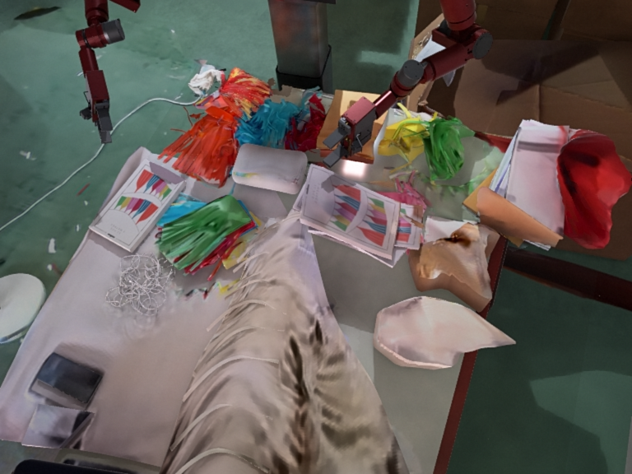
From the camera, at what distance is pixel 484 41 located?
1482mm

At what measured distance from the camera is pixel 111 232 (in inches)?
59.68

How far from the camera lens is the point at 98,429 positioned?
1296 millimetres

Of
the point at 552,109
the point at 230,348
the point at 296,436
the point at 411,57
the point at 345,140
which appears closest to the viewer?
the point at 296,436

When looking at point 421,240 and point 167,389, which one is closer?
point 167,389

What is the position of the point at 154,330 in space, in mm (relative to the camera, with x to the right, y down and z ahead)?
(-419, 242, 1402)

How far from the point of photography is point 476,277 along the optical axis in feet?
4.300

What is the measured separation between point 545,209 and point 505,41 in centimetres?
103.9

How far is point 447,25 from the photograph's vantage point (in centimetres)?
153.8

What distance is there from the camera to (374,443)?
44.80 inches

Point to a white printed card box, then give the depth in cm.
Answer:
(131, 214), 154.5 cm

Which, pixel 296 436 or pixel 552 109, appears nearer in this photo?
pixel 296 436

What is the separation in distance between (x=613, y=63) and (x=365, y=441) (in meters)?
1.761

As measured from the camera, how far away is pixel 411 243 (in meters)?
1.356

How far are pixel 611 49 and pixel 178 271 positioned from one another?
183.5cm

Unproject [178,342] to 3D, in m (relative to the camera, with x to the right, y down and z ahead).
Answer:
(-0.353, 0.271, 1.383)

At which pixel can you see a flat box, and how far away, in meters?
[377, 227], 1.340 meters

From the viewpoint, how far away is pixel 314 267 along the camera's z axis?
1351 millimetres

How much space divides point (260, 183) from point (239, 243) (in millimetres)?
186
